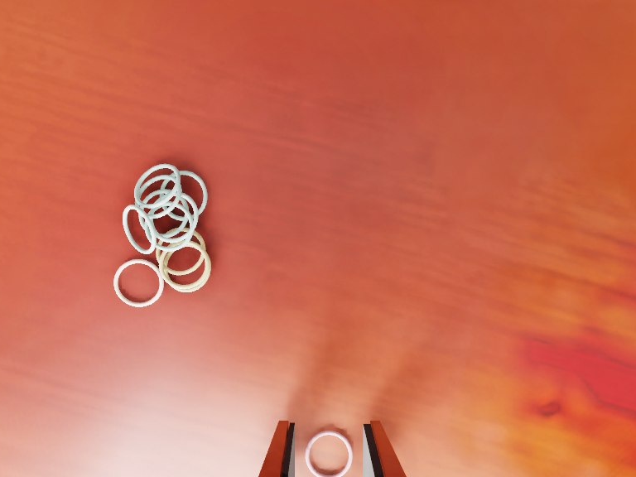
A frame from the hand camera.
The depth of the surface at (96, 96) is 0.196m.
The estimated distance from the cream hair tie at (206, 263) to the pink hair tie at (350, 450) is 0.098m.
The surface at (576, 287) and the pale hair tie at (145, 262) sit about 0.181m from each other.
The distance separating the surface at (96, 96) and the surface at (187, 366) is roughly 0.119m.
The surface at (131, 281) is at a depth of 0.197m.
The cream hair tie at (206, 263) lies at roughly 0.189m from the camera.
